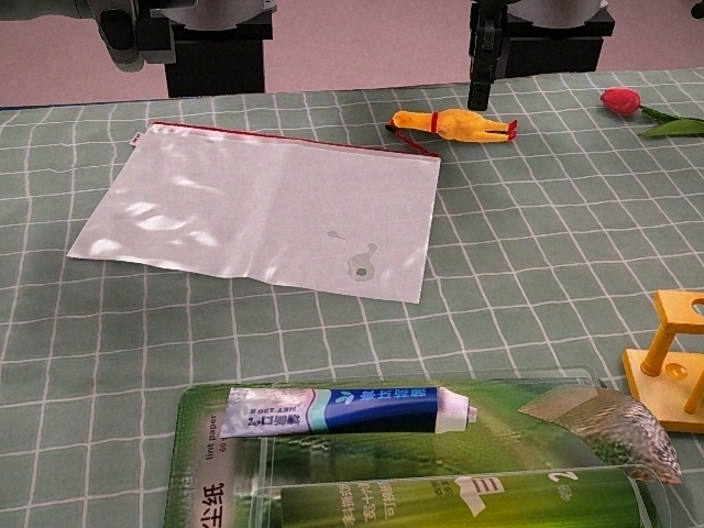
As the crow flies, the yellow rubber chicken at (443, 121) to the zipper bag at (303, 223) is 0.237 m.
The depth of the zipper bag at (303, 223) is 0.792 m.
The 3D distance between the tulip at (624, 101) and the point at (613, 431) comes to 0.535 m.
Along the optical axis, the point at (604, 28) lies beyond the yellow rubber chicken at (443, 121) by 0.231 m.
Along the optical axis, the tulip at (624, 101) is offset behind the point at (248, 427) by 0.407 m.
